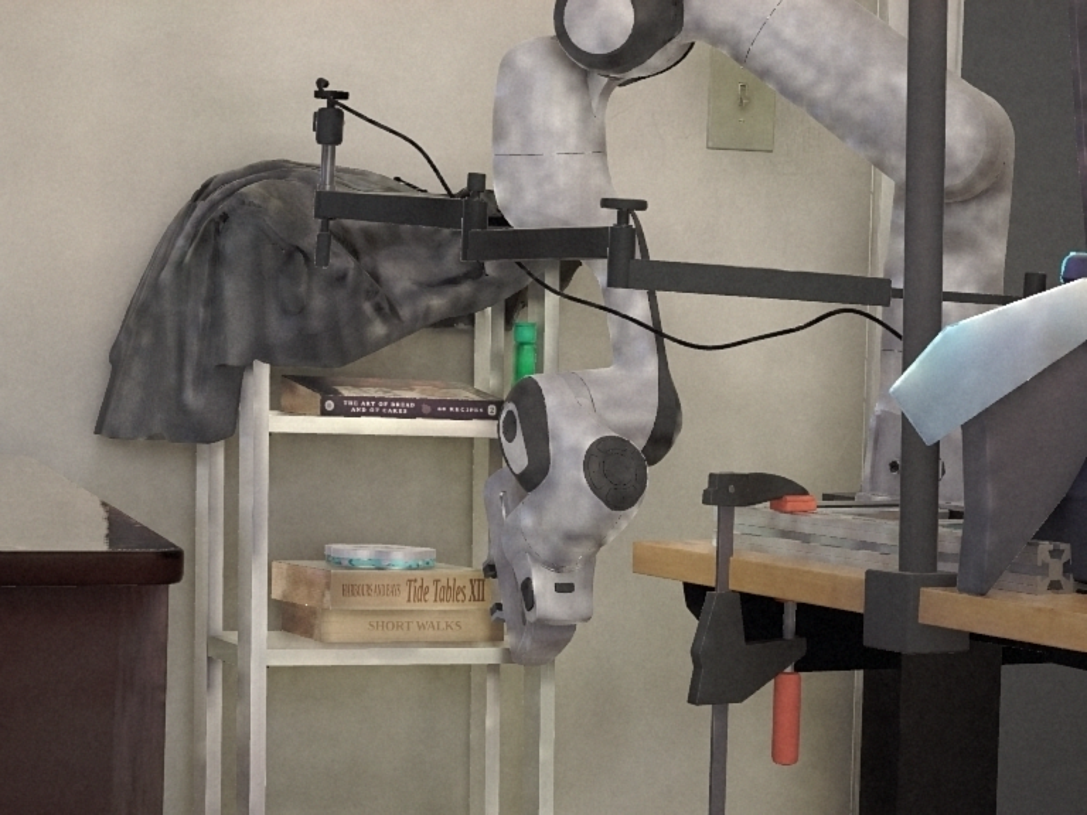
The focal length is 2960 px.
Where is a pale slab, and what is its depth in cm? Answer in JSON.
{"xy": [1049, 326], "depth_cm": 224.1}
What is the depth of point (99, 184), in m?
3.08
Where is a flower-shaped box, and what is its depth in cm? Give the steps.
Location: (385, 549)
Endpoints: (324, 552), (435, 552)
Size in the image = 435 − 324 = 111 px
Real size ≈ 11.5 cm
Depth = focal length × real size ÷ size in the image = 2960 × 11.5 ÷ 111 = 306.7 cm
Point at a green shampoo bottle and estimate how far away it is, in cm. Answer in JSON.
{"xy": [524, 333], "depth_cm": 301.1}
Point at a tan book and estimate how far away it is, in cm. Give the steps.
Location: (333, 587)
Endpoints: (272, 585), (491, 585)
Size in the image = 491 − 272 = 219 px
Real size ≈ 22.8 cm
Depth = focal length × real size ÷ size in the image = 2960 × 22.8 ÷ 219 = 308.2 cm
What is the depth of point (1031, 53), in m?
4.67
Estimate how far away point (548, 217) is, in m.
2.80
